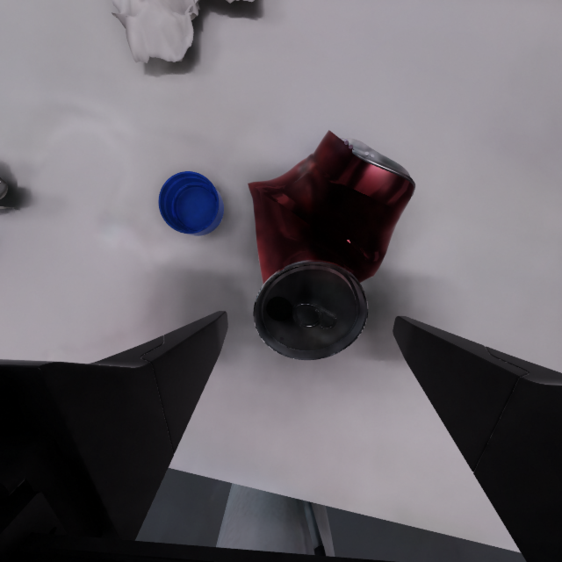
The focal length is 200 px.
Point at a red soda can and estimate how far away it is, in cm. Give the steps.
Position in the image: (323, 210)
Opposite edges: (271, 349), (349, 137)
Apparent span = √((349 − 271)² + (349 − 137)²) = 226 px
True span ≈ 11.1 cm
Depth = focal length × true span / apparent span = 200 × 11.1 / 226 = 9.8 cm
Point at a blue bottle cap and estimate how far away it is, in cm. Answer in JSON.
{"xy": [180, 206], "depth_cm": 14.3}
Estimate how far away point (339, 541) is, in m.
0.97
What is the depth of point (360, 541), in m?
0.96
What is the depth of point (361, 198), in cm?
9.6
